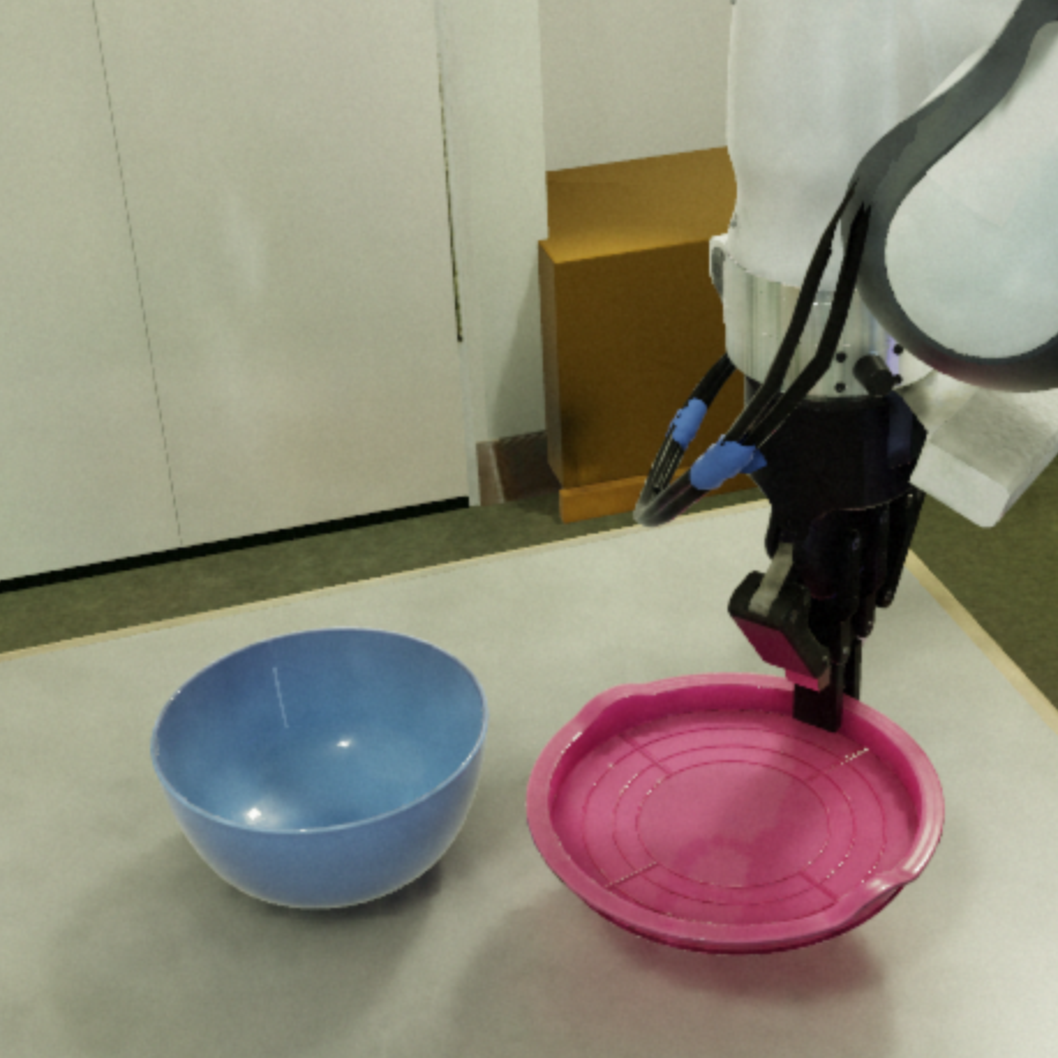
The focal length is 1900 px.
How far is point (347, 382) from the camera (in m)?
2.48
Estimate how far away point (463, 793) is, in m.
0.82
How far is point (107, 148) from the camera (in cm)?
224.4
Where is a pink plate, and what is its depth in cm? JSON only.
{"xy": [643, 772], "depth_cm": 83.9}
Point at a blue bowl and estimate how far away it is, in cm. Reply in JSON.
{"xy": [336, 802], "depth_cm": 90.0}
